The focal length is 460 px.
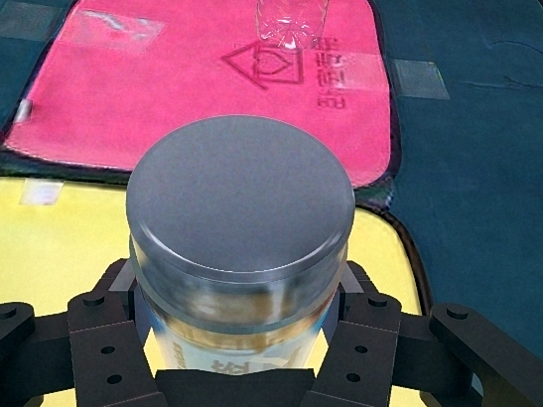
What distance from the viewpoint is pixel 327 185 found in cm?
10.2

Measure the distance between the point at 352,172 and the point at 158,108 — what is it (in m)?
0.156

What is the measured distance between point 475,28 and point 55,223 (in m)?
0.451

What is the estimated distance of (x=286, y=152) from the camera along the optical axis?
0.108 meters

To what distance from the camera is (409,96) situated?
406 millimetres

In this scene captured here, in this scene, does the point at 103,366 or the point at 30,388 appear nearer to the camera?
the point at 103,366

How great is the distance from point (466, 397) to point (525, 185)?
0.295m

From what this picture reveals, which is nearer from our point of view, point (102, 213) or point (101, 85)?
point (102, 213)

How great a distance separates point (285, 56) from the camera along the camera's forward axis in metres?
0.415

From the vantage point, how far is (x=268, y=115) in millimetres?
366

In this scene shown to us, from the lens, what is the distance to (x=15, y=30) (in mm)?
396

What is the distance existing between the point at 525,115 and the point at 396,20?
16.3cm

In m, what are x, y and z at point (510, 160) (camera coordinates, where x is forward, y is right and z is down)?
(0.374, 0.194, -0.035)

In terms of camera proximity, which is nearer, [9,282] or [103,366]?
[103,366]

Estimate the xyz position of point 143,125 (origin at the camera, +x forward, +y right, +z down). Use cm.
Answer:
(34.4, -9.5, -5.8)

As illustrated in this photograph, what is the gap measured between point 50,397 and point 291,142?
19.8 cm

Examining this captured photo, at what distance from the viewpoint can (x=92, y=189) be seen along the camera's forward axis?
0.999 ft

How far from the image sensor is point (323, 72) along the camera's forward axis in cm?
40.7

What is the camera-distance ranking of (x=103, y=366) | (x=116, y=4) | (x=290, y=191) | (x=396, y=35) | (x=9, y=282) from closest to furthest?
1. (x=103, y=366)
2. (x=290, y=191)
3. (x=9, y=282)
4. (x=116, y=4)
5. (x=396, y=35)

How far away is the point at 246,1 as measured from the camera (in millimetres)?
460

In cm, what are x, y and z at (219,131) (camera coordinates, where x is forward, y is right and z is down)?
(11.1, -1.2, -1.7)

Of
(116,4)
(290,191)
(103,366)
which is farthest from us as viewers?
(116,4)

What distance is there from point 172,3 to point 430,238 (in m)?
0.323
